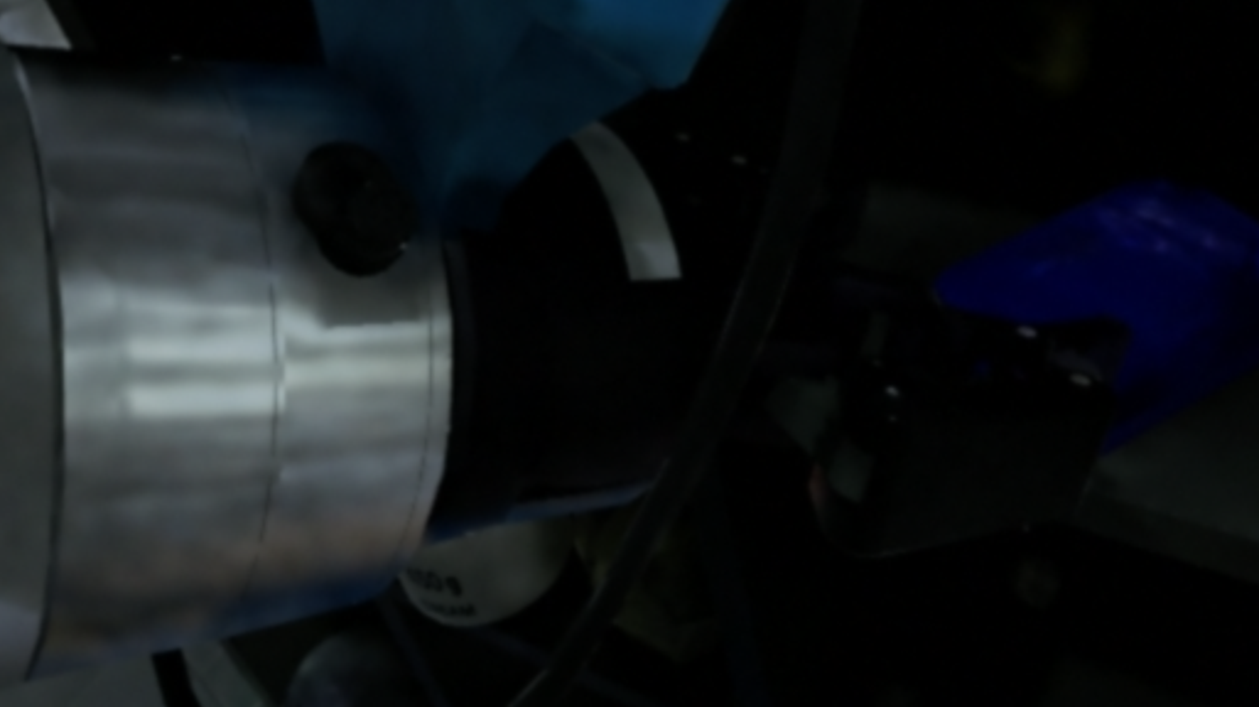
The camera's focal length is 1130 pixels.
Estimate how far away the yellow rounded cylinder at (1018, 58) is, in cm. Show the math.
True size ≈ 4.1 cm
Edges: (979, 58), (1089, 58)
Size in the image = 1089 - 979 = 110 px
Distance from the camera = focal length · true size / size in the image = 1130 · 4.1 / 110 = 42.1 cm
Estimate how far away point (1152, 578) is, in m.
0.574
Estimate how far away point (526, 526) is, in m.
0.572
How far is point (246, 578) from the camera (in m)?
0.148
